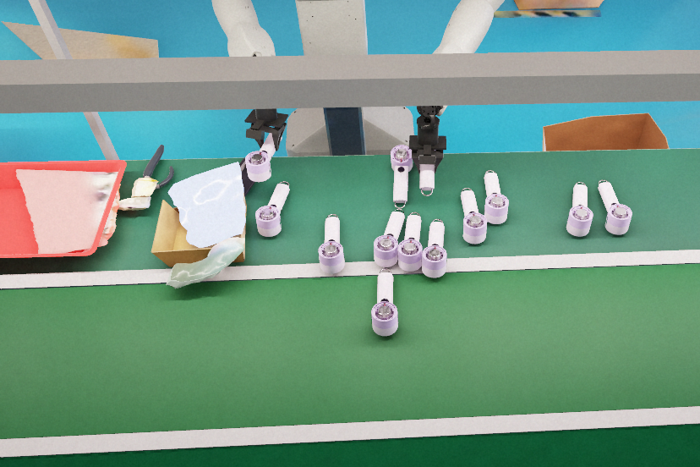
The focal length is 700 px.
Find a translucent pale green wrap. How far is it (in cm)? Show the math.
Pixel: (226, 252)
Endpoints: (166, 285), (243, 246)
Apparent size = √((243 - 166)² + (285 - 246)²) = 86 px
True size ≈ 21.2 cm
Depth = focal length × true size / apparent size = 700 × 21.2 / 86 = 172.6 cm
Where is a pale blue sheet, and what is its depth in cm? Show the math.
Pixel: (217, 213)
Endpoints: (179, 218), (243, 196)
Apparent size = √((243 - 179)² + (218 - 196)²) = 68 px
True size ≈ 18.4 cm
Depth = focal length × true size / apparent size = 700 × 18.4 / 68 = 189.4 cm
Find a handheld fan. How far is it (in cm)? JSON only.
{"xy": [497, 211], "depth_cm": 191.0}
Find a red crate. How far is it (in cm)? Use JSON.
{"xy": [72, 207], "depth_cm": 188.9}
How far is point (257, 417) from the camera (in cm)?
160.8
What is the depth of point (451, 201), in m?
2.002
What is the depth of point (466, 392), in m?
1.653
